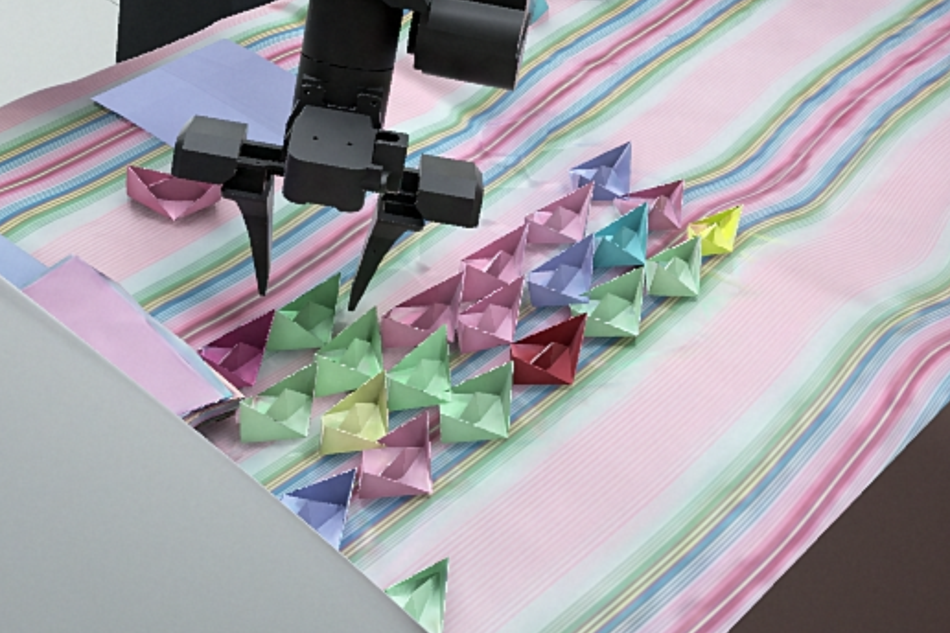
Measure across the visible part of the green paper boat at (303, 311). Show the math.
True span: about 3.5 cm
Edges: (280, 308), (334, 316)
Apparent span = sqrt((334 - 280)^2 + (316 - 308)^2) = 55 px
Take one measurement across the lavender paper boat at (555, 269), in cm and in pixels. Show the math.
True span: about 3.9 cm
Edges: (532, 271), (592, 268)
Apparent span = sqrt((592 - 532)^2 + (271 - 268)^2) = 60 px
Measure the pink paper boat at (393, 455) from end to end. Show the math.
True span: about 3.9 cm
Edges: (363, 457), (430, 453)
Apparent span = sqrt((430 - 363)^2 + (457 - 453)^2) = 67 px
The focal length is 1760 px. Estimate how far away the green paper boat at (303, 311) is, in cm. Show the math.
Distance = focal length * true span / apparent span = 1760 * 3.5 / 55 = 112.0 cm
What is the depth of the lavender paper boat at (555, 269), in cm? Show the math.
Distance = focal length * true span / apparent span = 1760 * 3.9 / 60 = 114.4 cm
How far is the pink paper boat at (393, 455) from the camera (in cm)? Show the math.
Distance = focal length * true span / apparent span = 1760 * 3.9 / 67 = 102.4 cm
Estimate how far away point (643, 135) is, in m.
1.31
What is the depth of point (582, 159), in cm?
128.1
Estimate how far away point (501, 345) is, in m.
1.09
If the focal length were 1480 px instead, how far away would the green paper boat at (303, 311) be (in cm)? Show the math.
Distance = focal length * true span / apparent span = 1480 * 3.5 / 55 = 94.2 cm
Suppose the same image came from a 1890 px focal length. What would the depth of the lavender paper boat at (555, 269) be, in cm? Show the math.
Distance = focal length * true span / apparent span = 1890 * 3.9 / 60 = 122.8 cm
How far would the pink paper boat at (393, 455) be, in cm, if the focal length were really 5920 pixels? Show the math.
Distance = focal length * true span / apparent span = 5920 * 3.9 / 67 = 344.6 cm
